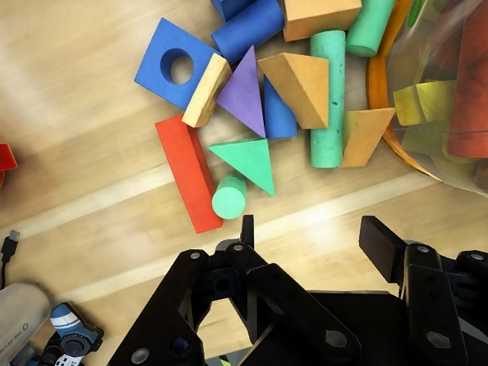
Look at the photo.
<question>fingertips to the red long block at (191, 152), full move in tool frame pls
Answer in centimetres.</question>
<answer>10.8 centimetres left, 1.9 centimetres up and 15.7 centimetres forward</answer>
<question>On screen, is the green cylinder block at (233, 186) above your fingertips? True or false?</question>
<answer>True</answer>
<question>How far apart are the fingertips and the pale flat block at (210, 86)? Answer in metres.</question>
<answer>0.171 metres</answer>
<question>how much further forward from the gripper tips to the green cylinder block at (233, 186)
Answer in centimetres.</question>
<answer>12.7 centimetres</answer>
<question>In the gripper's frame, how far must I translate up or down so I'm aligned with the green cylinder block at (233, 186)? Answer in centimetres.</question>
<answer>1.4 centimetres down</answer>
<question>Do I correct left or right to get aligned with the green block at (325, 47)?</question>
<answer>Right</answer>
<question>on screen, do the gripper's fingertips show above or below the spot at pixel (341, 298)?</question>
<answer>Above</answer>
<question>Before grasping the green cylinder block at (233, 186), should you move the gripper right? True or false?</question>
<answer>False</answer>
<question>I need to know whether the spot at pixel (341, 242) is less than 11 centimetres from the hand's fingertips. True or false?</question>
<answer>False</answer>
